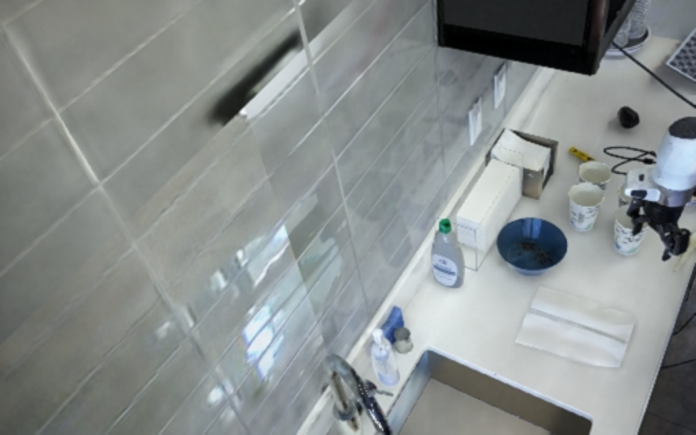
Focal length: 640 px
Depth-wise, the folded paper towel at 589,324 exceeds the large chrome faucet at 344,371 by 0.4 metres.
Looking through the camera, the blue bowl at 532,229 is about 1.7 metres away.
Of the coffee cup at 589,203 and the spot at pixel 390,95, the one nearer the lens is the spot at pixel 390,95.
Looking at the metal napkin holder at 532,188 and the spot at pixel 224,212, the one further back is the metal napkin holder at 532,188.
